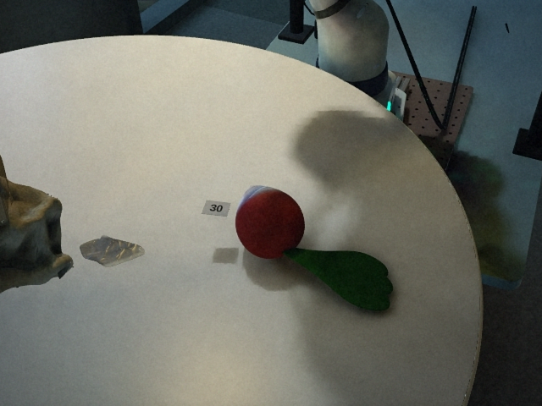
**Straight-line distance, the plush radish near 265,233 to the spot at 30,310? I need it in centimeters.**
26 cm.

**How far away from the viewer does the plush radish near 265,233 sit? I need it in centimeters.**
64 cm.

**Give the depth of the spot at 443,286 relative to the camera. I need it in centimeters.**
66 cm.

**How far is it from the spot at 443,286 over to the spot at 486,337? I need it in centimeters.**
135 cm.

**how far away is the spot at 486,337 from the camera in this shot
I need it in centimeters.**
189 cm.

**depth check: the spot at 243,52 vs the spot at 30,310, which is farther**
The spot at 243,52.

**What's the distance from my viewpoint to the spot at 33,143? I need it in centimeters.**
86 cm.

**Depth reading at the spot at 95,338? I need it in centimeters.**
63 cm.

